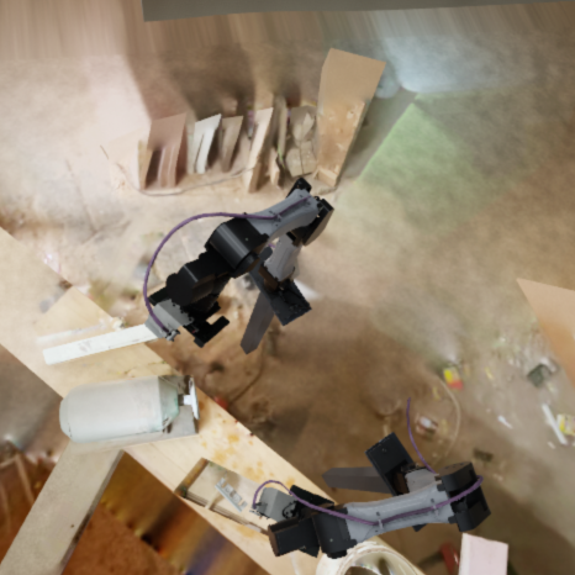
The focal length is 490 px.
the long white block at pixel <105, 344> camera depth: 117.6 centimetres
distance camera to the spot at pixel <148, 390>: 98.2 centimetres
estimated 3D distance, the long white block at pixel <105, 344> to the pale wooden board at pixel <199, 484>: 40.7 centimetres
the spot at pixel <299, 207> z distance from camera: 91.5 centimetres
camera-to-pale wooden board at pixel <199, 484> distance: 112.7 centimetres
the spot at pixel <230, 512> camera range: 111.8 centimetres
